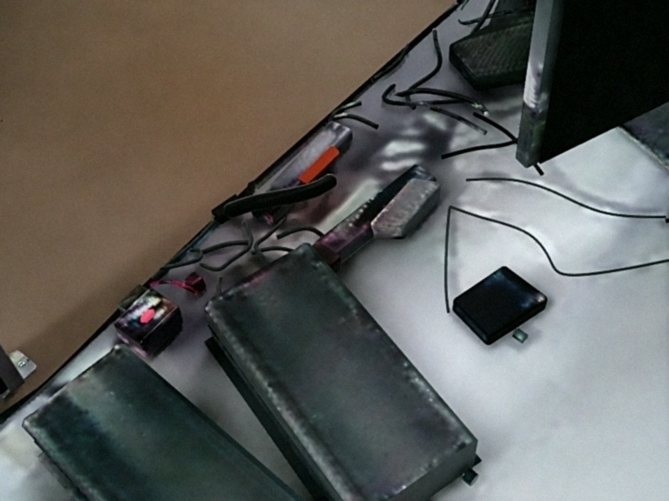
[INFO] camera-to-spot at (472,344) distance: 0.841 m
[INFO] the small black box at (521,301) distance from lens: 0.847 m
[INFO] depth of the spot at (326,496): 0.756 m
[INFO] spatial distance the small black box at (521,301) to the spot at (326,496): 0.254 m
